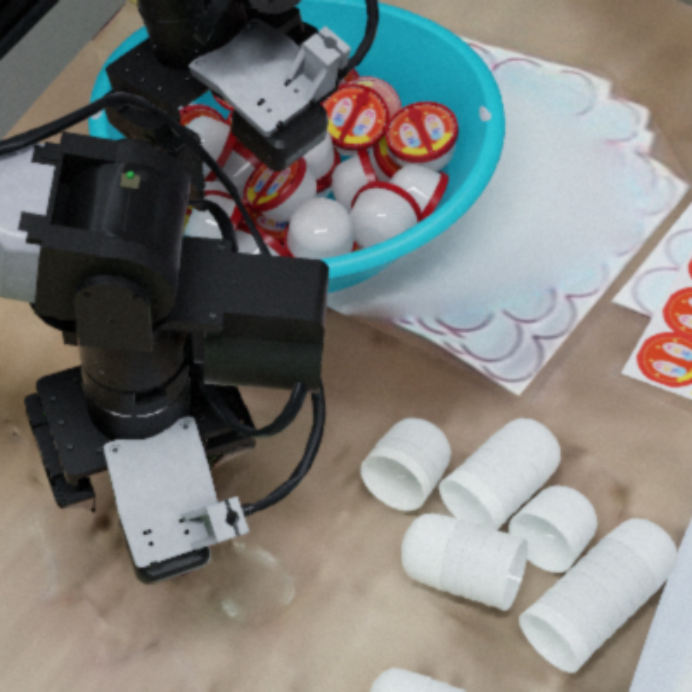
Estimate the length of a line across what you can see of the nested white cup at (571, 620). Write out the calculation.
Actual size ≈ 4.3 cm
Opposite edges: (544, 593), (598, 646)
Apparent size = sqrt((598 - 544)^2 + (646 - 593)^2) = 76 px
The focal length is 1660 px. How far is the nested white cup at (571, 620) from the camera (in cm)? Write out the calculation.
Distance = focal length * actual size / apparent size = 1660 * 4.3 / 76 = 93.9 cm
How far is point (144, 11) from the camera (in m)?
0.92
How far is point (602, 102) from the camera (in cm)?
123.1
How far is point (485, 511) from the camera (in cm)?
106.2
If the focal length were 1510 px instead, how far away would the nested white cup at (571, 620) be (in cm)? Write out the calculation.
Distance = focal length * actual size / apparent size = 1510 * 4.3 / 76 = 85.4 cm
